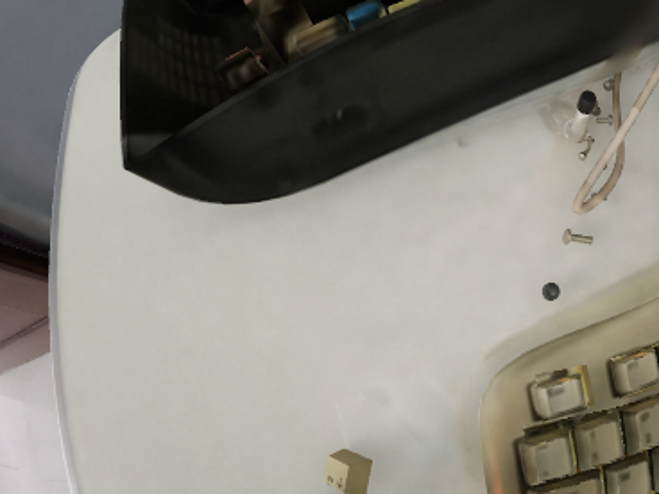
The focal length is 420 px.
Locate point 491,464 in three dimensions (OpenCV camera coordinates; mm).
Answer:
(56, 77, 126)

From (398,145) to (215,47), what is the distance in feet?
0.433

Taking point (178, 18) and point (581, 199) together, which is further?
point (178, 18)

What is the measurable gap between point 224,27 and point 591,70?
21.0 centimetres

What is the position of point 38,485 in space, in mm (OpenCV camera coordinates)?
(-838, 694, 860)

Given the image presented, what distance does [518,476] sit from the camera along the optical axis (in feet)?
0.397

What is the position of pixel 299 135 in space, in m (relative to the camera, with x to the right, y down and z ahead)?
(-0.011, -0.041, 0.149)

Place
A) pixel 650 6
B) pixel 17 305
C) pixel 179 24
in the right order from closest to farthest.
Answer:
pixel 650 6
pixel 179 24
pixel 17 305

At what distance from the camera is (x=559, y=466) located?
0.111 m

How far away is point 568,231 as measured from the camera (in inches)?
5.79

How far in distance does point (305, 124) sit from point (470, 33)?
66 millimetres

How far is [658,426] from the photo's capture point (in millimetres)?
101

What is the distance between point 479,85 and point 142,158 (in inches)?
5.09

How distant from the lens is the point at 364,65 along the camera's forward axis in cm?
12.4

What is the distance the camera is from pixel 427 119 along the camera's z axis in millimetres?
164

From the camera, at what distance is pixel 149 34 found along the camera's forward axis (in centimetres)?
18.1

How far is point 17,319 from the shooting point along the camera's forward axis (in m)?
0.697

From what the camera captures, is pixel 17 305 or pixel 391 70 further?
pixel 17 305

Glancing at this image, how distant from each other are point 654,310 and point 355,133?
0.134 m

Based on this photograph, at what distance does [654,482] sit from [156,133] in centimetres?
23.6

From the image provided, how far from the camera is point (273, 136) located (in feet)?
0.473

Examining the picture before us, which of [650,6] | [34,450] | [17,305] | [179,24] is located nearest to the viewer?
[650,6]
